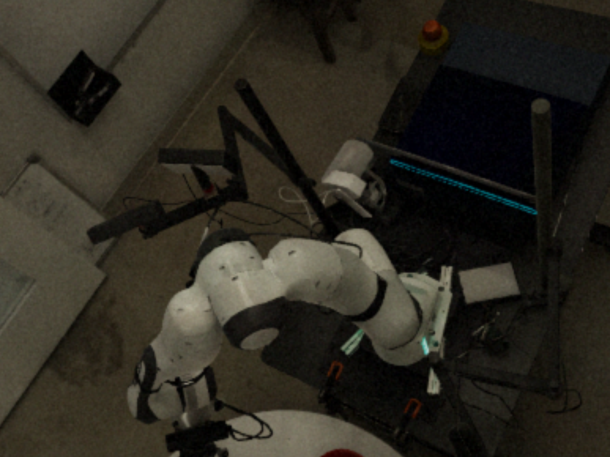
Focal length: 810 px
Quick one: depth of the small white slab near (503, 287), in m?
1.89

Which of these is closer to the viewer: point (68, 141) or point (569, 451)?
point (569, 451)

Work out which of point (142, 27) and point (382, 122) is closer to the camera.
point (382, 122)

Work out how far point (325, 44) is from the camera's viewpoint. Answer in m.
3.24

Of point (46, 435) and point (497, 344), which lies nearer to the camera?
point (497, 344)

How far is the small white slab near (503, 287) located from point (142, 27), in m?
1.73

